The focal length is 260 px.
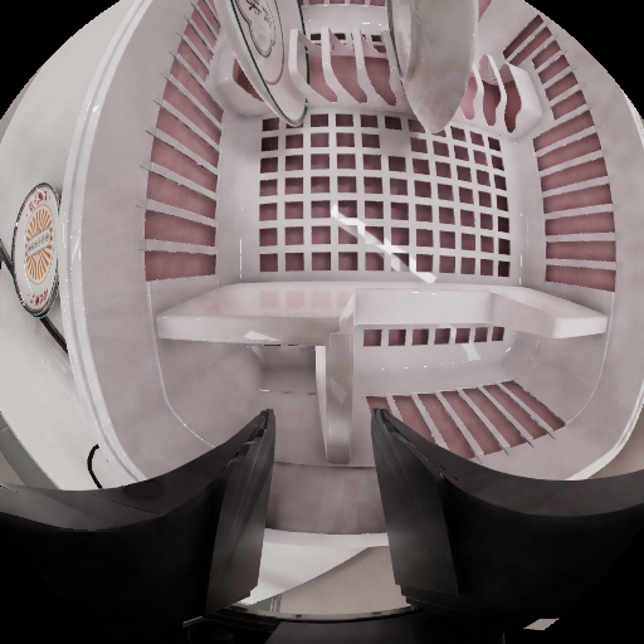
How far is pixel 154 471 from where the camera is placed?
0.279 feet

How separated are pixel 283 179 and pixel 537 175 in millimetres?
221

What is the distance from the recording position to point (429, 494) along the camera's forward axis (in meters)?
0.05

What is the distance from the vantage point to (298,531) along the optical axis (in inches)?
3.18

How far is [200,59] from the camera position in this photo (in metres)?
0.10

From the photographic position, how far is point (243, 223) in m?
0.18

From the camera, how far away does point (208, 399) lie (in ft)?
0.47

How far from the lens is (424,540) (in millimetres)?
45

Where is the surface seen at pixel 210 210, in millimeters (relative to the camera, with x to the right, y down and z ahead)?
(-80, -80, 165)

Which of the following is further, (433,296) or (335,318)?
(433,296)

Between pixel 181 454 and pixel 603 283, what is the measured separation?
279mm

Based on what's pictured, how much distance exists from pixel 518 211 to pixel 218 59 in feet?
0.92

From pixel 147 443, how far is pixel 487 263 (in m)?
0.27

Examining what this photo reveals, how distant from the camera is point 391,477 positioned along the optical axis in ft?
0.25

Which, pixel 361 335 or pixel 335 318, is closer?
pixel 335 318

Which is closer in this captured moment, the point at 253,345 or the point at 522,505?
the point at 522,505

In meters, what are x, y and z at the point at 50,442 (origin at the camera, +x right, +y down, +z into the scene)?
(-0.537, 0.238, 0.275)
